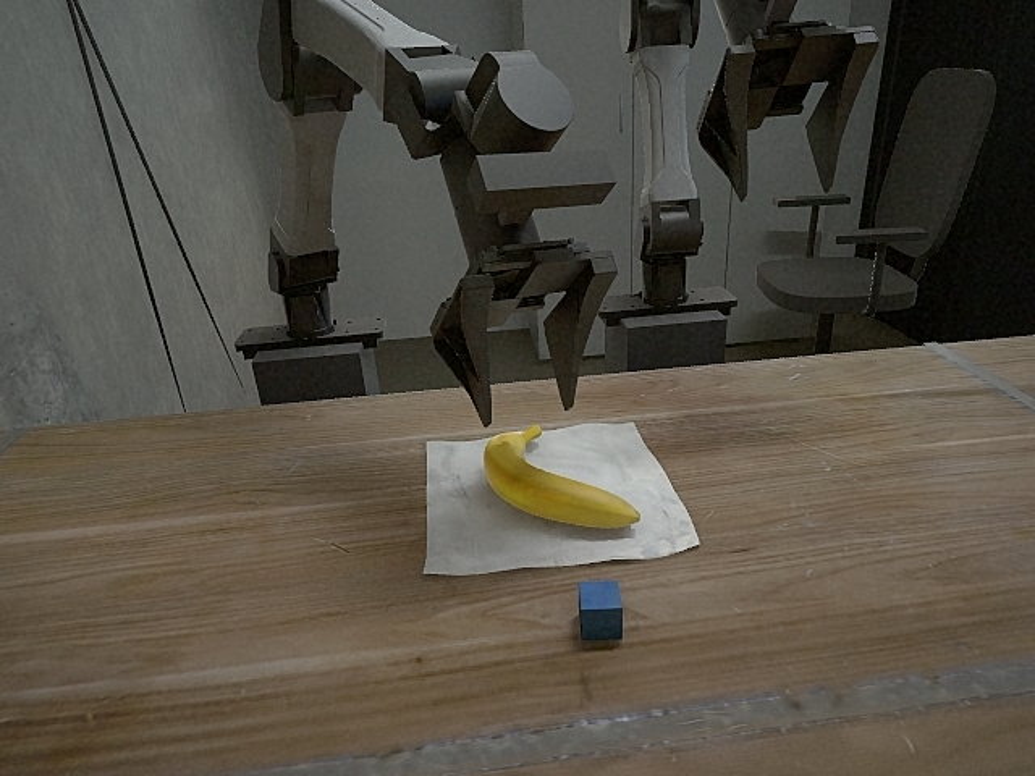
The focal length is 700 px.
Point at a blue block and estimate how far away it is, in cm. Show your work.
Position in the image: (600, 613)
Opposite edges: (599, 582), (601, 639)
Size in the image = √((601 - 599)² + (639 - 582)²) = 57 px
True size ≈ 3.5 cm
Distance from the camera = focal length · true size / size in the image = 700 · 3.5 / 57 = 43.0 cm
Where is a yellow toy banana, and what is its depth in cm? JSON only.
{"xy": [547, 490], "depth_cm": 53.7}
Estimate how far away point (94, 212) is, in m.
1.36
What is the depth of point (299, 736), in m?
0.39
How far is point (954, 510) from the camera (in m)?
0.54
